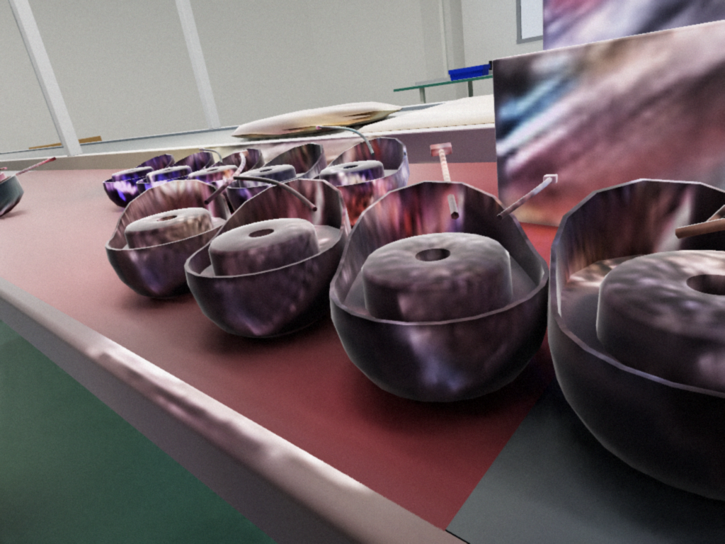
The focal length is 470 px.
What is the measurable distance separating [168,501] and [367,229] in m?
1.25

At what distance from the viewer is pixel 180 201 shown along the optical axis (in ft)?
1.02

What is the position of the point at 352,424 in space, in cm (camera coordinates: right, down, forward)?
(-0.3, 4.4, 13.7)

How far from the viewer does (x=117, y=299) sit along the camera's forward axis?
0.869 ft

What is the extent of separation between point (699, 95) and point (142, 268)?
26.1 cm

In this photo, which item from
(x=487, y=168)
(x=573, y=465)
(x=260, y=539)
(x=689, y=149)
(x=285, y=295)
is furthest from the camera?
(x=260, y=539)

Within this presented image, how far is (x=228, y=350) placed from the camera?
189mm

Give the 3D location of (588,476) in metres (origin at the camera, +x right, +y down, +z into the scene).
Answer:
(0.052, 0.047, 0.108)

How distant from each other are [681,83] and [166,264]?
0.25 meters

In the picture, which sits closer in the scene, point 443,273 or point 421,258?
point 443,273

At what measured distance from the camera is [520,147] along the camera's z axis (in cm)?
26.7

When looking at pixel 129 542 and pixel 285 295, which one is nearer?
pixel 285 295

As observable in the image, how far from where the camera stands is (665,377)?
9.4cm

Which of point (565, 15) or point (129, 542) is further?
point (129, 542)

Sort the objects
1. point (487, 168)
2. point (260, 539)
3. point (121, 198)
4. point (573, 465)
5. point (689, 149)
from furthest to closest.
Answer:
point (260, 539) → point (121, 198) → point (487, 168) → point (689, 149) → point (573, 465)

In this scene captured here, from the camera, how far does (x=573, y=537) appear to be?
0.10 m

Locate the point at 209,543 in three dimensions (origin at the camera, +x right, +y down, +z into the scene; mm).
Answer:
(-338, 599, 1043)

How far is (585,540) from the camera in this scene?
9.4 centimetres

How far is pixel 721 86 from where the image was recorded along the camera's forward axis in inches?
7.49

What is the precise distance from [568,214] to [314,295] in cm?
9.3

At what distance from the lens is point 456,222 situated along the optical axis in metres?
0.19

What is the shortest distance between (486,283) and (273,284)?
0.08 meters

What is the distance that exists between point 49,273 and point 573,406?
1.163 ft
